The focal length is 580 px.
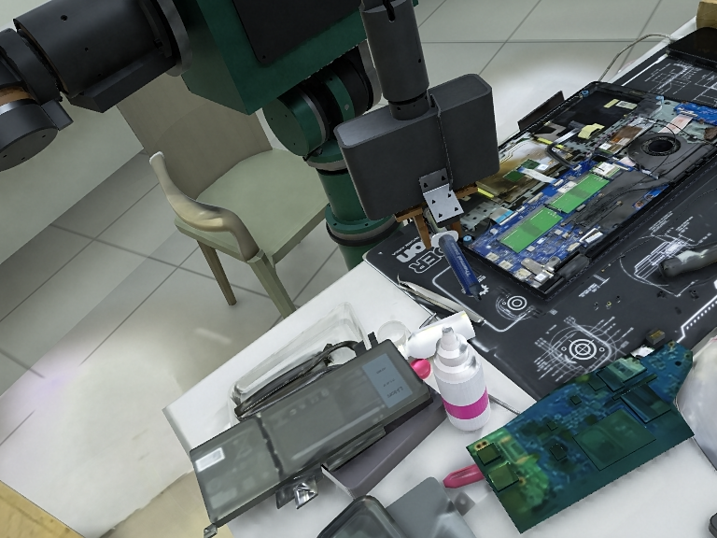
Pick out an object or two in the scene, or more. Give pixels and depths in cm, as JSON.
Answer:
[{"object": "thermal paste syringe", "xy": [456, 261], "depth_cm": 57.4}, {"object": "circuit board", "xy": [551, 453], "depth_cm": 45.6}, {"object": "white bottle", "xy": [462, 405], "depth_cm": 48.7}, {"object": "memory module", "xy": [533, 227], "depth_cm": 65.3}, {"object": "grey laptop battery", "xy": [250, 467], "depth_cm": 48.9}]

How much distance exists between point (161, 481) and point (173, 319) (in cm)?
63.1

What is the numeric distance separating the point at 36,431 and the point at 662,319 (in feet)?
6.308

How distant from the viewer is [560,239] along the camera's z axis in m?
0.632

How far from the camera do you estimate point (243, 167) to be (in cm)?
181.8

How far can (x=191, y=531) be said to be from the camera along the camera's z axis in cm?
145.8

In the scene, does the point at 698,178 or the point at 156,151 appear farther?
the point at 156,151

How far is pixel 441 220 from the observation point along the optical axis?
0.539 m

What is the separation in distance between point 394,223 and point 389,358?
1.681 ft

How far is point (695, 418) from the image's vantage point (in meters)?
0.463

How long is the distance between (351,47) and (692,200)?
468 mm

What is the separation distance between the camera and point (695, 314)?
1.764ft

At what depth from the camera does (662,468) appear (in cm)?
45.2

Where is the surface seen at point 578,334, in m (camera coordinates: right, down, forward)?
(0.211, 0.063, 0.557)

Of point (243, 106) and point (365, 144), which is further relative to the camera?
point (243, 106)

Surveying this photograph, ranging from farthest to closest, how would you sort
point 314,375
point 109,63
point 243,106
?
point 243,106 → point 109,63 → point 314,375

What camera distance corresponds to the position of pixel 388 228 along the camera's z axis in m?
1.011

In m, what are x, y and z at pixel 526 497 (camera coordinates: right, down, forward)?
(0.125, 0.171, 0.434)
